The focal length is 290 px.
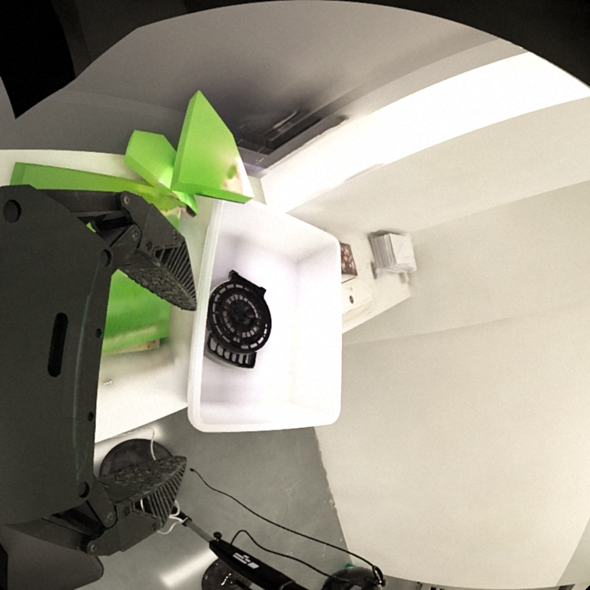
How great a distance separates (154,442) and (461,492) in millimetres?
1703

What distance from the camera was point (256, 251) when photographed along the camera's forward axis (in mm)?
485

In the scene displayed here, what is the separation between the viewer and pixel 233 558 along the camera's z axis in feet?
1.561

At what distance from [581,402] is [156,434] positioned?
6.560ft

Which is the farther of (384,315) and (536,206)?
(384,315)

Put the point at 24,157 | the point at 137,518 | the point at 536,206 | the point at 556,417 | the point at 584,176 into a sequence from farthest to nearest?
1. the point at 556,417
2. the point at 536,206
3. the point at 584,176
4. the point at 24,157
5. the point at 137,518

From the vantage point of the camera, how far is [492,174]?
0.502 m

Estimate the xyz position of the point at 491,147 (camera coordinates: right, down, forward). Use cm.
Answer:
(34.0, -25.5, 36.6)

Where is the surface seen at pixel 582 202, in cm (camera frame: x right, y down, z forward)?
(106.7, -34.3, 62.9)

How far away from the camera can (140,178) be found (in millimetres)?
362

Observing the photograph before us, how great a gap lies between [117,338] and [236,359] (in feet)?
0.562

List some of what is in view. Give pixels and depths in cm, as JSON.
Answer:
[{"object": "black fan motor cover", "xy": [239, 312], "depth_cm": 40.7}, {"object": "black stand fan", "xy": [276, 581], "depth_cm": 39.0}]

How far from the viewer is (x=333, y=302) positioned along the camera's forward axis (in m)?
0.459

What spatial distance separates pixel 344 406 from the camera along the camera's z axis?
1655mm

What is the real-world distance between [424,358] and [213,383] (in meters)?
1.215

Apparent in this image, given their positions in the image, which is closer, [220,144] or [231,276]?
[220,144]

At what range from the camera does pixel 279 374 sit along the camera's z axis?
18.33 inches

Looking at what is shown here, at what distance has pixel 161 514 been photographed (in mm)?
101
